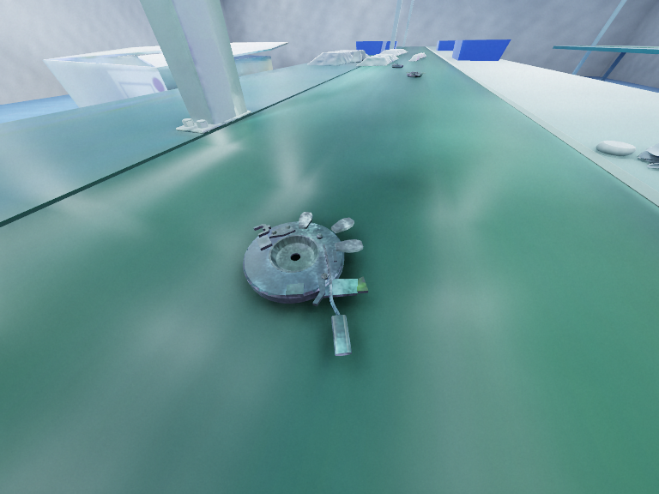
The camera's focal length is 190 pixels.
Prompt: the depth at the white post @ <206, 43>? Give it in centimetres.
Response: 19.1 cm

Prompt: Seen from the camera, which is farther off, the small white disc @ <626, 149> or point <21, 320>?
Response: the small white disc @ <626, 149>

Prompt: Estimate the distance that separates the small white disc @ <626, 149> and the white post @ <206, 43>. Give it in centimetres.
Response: 38.3 cm

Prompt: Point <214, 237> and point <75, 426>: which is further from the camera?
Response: point <214, 237>

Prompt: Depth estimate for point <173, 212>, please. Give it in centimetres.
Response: 11.5 cm

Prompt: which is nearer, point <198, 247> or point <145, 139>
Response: point <198, 247>

